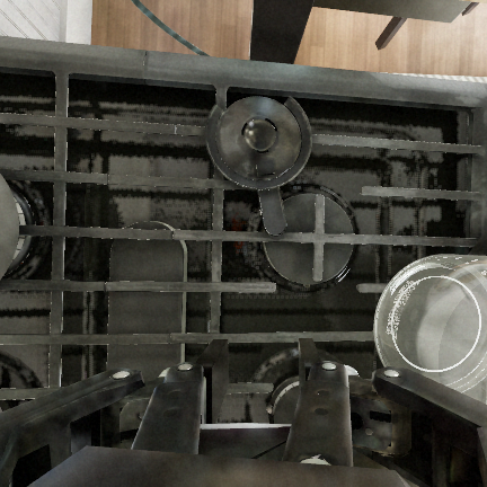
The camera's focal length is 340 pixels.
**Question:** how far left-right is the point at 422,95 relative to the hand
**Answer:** Right: 16.0 cm.

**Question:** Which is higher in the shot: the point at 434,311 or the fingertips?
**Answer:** The point at 434,311.

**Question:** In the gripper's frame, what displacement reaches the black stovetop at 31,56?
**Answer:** Left: 22.0 cm, up: 22.6 cm, forward: 15.2 cm.

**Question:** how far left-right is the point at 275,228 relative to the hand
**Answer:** Right: 0.4 cm.

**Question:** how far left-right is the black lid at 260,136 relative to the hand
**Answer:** Left: 1.0 cm.

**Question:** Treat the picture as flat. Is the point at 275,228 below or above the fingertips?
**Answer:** Above.

